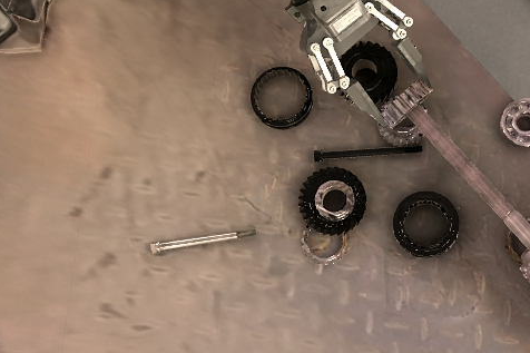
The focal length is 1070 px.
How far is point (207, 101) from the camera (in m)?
1.166
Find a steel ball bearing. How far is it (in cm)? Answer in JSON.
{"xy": [512, 137], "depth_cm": 111.2}
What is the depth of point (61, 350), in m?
1.115
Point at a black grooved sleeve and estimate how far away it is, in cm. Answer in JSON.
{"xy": [452, 212], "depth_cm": 109.3}
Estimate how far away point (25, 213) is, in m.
1.153
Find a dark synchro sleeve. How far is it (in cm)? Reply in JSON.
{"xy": [270, 72], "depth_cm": 114.5}
